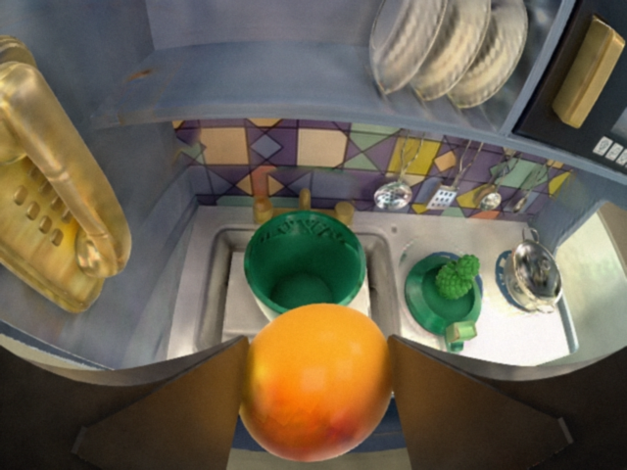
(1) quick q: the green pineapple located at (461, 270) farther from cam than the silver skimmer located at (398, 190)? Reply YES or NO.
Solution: NO
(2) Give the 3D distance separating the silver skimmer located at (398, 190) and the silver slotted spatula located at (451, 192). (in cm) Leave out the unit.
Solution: 6.8
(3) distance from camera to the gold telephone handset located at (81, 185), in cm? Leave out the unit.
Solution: 8.5
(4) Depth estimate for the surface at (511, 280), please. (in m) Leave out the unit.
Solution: 0.314
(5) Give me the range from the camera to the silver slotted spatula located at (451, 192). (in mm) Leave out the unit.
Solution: 325
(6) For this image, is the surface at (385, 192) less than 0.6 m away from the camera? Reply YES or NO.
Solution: YES
